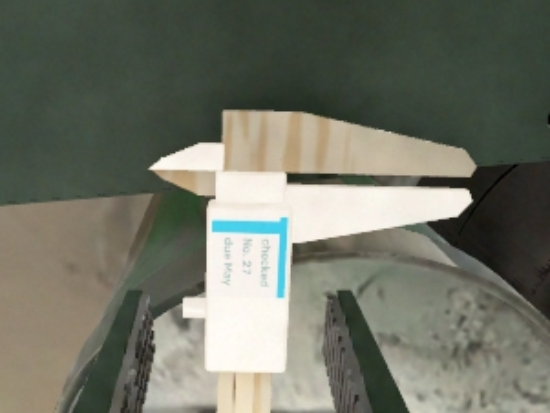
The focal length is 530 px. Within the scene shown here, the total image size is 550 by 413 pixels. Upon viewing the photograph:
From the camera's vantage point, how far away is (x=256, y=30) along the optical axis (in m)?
0.230

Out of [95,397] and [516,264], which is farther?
[516,264]

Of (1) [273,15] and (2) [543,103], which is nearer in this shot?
(1) [273,15]

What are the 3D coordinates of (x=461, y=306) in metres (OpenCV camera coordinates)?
(0.086, 0.046, 0.254)

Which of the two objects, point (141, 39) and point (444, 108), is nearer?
point (141, 39)

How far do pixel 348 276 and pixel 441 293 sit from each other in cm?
4.5

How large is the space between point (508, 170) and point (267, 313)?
1.209 feet

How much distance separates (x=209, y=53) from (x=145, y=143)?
0.165ft

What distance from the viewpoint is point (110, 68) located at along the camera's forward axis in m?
0.227

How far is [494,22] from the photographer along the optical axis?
0.242 m

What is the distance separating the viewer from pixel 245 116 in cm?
18.9

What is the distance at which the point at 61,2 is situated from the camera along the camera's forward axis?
0.708 feet

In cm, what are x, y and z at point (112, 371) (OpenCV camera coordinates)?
(-4.0, 4.0, 12.5)

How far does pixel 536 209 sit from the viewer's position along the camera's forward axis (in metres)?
0.441

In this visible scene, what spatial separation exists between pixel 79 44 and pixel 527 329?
0.245 metres

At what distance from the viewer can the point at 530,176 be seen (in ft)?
1.546

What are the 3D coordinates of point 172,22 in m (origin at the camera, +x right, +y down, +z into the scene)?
(-0.045, -0.079, 0.224)

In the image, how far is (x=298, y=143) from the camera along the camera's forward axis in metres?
0.193

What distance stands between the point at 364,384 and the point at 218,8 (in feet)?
0.547

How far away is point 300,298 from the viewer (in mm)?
242

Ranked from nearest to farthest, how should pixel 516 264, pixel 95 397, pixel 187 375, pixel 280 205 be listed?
pixel 95 397 < pixel 280 205 < pixel 187 375 < pixel 516 264

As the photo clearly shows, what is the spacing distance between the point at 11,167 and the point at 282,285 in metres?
0.139

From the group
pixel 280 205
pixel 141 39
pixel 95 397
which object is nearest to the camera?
pixel 95 397
